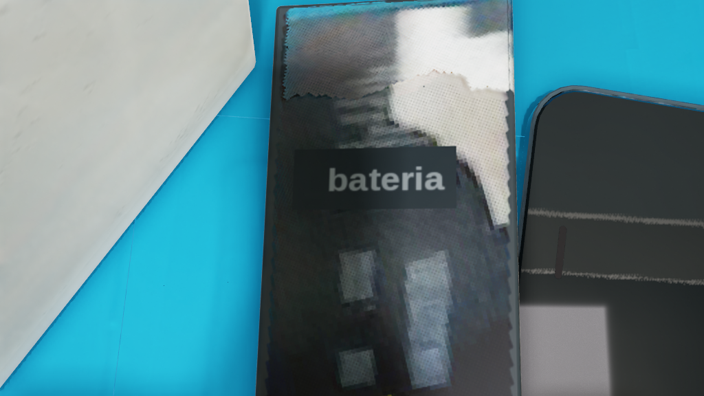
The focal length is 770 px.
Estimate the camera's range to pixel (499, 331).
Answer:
5.4 inches
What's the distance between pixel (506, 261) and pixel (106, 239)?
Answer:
2.9 inches
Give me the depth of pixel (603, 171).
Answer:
5.8 inches
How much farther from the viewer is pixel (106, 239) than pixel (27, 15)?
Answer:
2.6 inches
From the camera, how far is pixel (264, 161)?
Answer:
6.1 inches
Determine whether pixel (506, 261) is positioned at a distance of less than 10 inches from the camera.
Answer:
Yes
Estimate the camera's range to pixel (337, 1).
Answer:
6.4 inches
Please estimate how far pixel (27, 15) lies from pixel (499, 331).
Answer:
3.7 inches
